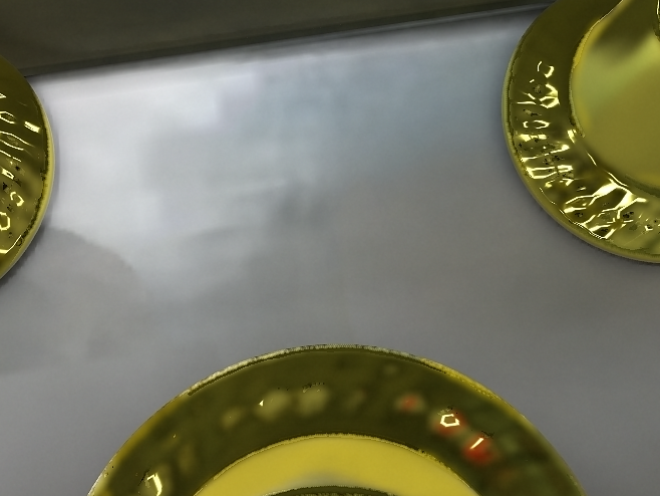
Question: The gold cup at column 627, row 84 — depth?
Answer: ~22.2 cm.

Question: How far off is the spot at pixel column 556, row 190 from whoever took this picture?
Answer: ~25.4 cm.

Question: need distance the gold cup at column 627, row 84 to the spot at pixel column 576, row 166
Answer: ~3.5 cm.

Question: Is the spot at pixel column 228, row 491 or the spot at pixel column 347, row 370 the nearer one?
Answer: The spot at pixel column 228, row 491.

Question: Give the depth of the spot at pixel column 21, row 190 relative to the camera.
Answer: ~25.4 cm.

